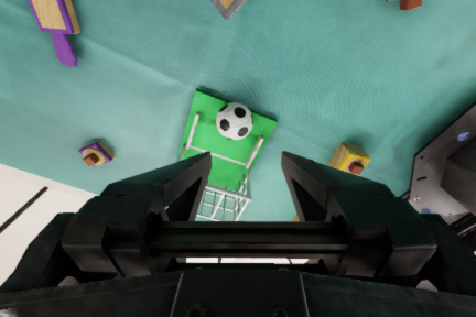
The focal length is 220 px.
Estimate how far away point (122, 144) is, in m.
0.314
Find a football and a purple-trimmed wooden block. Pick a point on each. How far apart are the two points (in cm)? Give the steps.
Football: at (237, 120), depth ≈ 23.7 cm
Purple-trimmed wooden block: at (61, 12), depth ≈ 20.9 cm
Difference across the image ≈ 19.5 cm
Depth difference = 23.7 − 20.9 = 2.8 cm
Distance = √(difference across the image² + depth difference²) = √(19.5² + 2.8²) = 19.7 cm
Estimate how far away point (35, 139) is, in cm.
30.9
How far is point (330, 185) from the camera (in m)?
0.089
